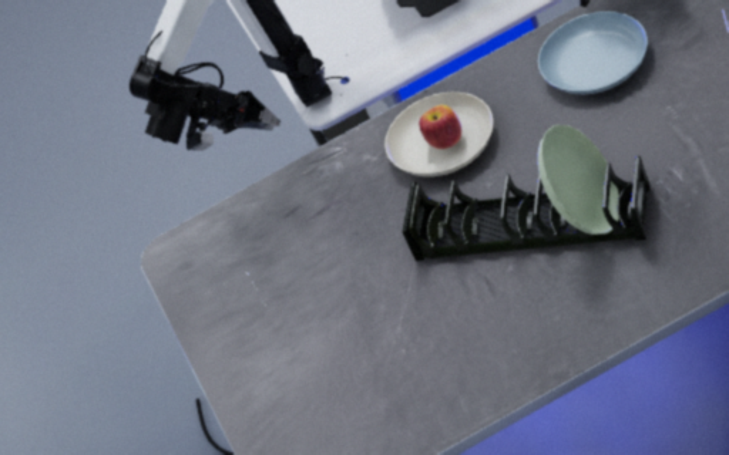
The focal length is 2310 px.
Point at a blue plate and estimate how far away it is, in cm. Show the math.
Position in the image: (571, 57)
Edge pixels: (539, 52), (646, 52)
Size in pixels = 646 - 539 = 107 px
Real size ≈ 19.1 cm
Depth = focal length × real size / size in pixels = 2310 × 19.1 / 107 = 412.3 cm
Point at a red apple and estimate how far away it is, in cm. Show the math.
Position in the image: (442, 122)
Edge pixels: (431, 108), (450, 147)
Size in pixels = √((450 - 431)² + (147 - 108)²) = 43 px
Real size ≈ 7.7 cm
Depth = focal length × real size / size in pixels = 2310 × 7.7 / 43 = 413.7 cm
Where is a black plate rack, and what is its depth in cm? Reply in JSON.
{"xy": [477, 226], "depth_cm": 388.2}
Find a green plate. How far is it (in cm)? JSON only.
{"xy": [560, 147], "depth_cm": 378.9}
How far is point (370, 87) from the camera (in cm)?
422.1
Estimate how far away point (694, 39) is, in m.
4.033
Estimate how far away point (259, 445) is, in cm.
371.7
